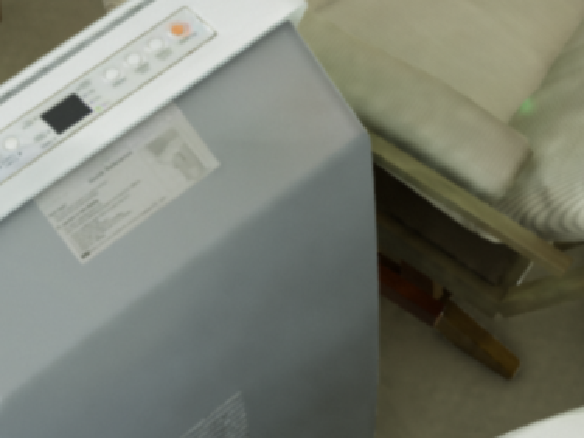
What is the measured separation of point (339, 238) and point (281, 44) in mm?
215

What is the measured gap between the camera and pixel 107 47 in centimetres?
164.8

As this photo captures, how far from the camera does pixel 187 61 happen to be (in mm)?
1634

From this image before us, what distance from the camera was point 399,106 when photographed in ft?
6.224

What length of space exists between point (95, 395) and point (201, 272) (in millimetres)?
148

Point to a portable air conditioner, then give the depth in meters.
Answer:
[146, 227], 1.601 meters

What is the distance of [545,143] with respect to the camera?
6.368 ft

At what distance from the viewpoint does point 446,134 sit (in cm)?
189.5

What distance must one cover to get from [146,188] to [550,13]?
762 mm

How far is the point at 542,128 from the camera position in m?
1.984

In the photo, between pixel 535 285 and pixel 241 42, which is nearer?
pixel 241 42

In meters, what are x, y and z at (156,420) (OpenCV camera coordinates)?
(-0.132, 0.195, 1.742)

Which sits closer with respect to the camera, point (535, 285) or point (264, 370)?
point (264, 370)

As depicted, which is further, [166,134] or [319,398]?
[319,398]

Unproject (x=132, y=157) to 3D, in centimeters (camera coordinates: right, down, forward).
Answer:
(-14.3, -5.5, 160.7)

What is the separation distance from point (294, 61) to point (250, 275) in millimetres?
206

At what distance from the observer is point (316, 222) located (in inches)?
67.71

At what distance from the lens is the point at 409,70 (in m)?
1.917
